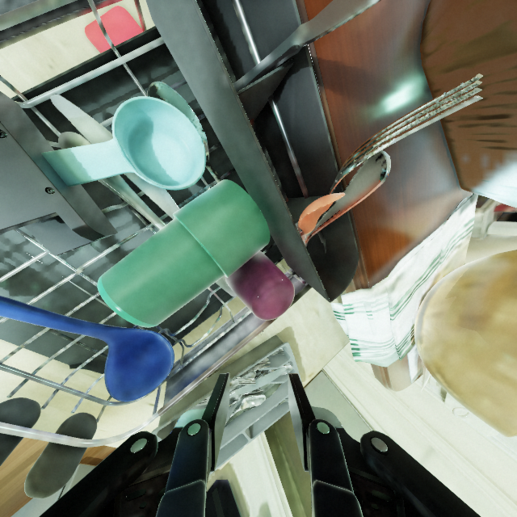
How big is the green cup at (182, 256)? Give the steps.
True size ≈ 13.9 cm
Edges: (110, 307), (257, 206)
Size in the image = √((257 − 110)² + (307 − 206)²) = 178 px
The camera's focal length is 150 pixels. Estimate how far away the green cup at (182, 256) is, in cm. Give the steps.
Distance from the camera = focal length × true size / size in the image = 150 × 13.9 / 178 = 11.7 cm
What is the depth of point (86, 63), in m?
0.14
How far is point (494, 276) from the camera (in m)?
0.20
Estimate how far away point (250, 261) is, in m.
0.20
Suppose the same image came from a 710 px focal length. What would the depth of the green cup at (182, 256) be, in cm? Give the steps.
Distance from the camera = focal length × true size / size in the image = 710 × 13.9 / 178 = 55.4 cm
